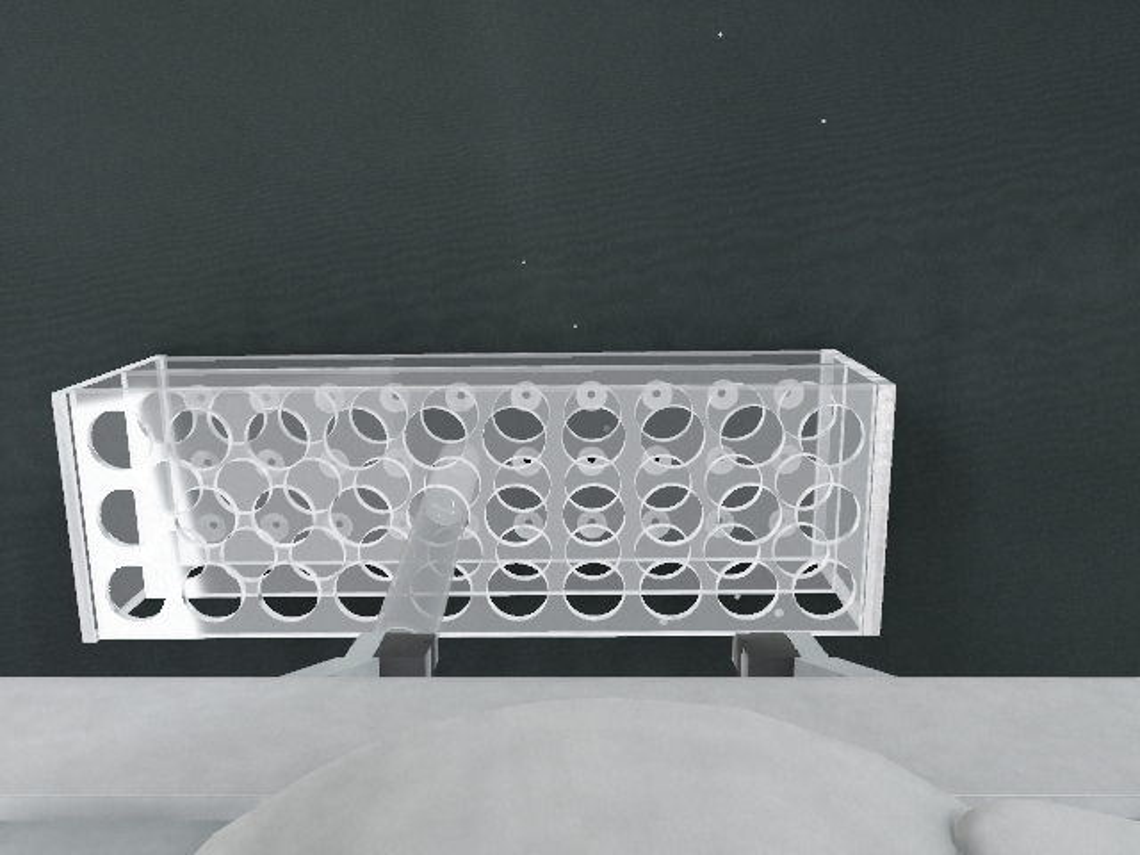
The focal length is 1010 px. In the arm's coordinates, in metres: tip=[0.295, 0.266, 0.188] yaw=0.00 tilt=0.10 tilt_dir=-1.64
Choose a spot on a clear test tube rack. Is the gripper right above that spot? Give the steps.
Clear test tube rack: pixel (317, 421)
Spot straight below the gripper: (581, 447)
Error right in the picture ≈ -0.079 m
Error up in the picture ≈ 0.025 m
Picture right, in the arm's axes = (cos(yaw), sin(yaw)) = (cos(0.00), sin(0.00)) = (1.000, 0.000)
Picture up, in the arm's axes = (-sin(yaw), cos(yaw)) = (0.000, 1.000)
Move = error right · picture right + error up · picture up = -0.079 · (1.000, 0.000) + 0.025 · (0.000, 1.000) = (-0.079, 0.025) m
Goal = tip + move = (0.295, 0.266) + (-0.079, 0.025) = (0.216, 0.291) m
Length of the move = √((-0.079)² + 0.025²) = 0.083 m
Lined up (within 0.02 m)? 0.083 ≥ 0.02, so no
